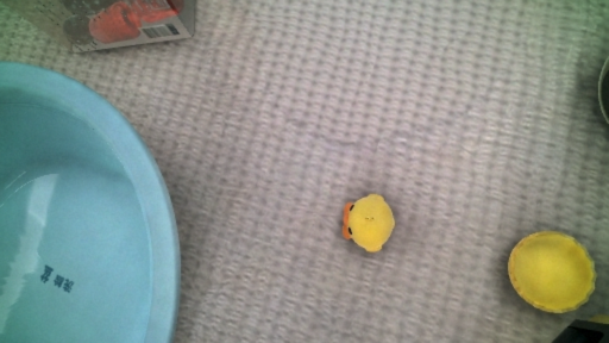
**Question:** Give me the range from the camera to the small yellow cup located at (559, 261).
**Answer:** 0.272 m

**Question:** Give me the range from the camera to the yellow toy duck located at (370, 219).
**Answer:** 0.259 m

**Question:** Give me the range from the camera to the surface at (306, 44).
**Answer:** 0.328 m

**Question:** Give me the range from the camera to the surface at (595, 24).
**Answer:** 0.304 m

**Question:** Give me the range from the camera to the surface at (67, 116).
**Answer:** 0.262 m

